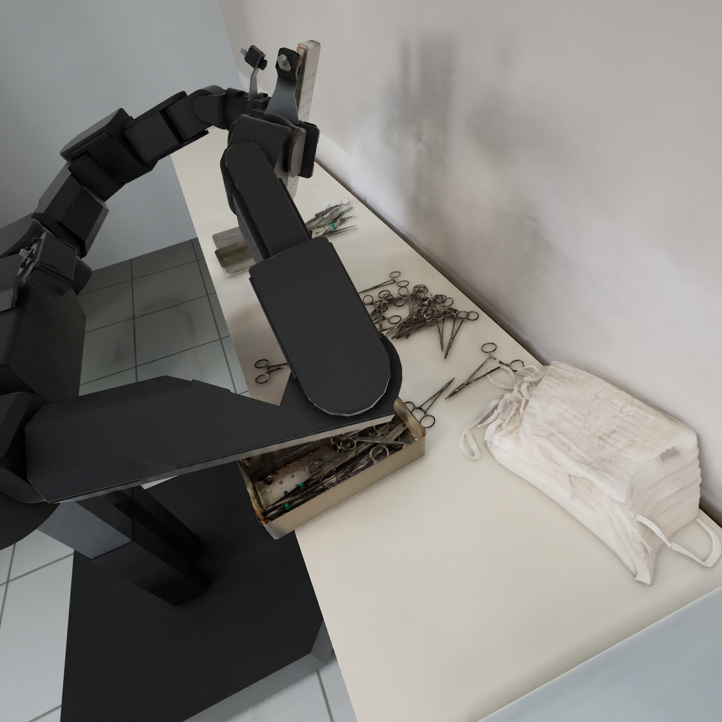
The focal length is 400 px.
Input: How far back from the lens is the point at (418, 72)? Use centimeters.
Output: 78.4 cm
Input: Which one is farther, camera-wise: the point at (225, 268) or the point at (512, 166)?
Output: The point at (225, 268)
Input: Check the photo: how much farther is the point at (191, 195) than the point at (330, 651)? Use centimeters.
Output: 39.1 cm
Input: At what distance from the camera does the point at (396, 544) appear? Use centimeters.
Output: 54.5 cm
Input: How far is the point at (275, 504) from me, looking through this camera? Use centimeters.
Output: 59.1 cm
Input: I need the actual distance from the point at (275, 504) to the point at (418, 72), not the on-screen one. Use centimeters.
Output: 82.8 cm
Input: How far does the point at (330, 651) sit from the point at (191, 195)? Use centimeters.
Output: 150.7 cm
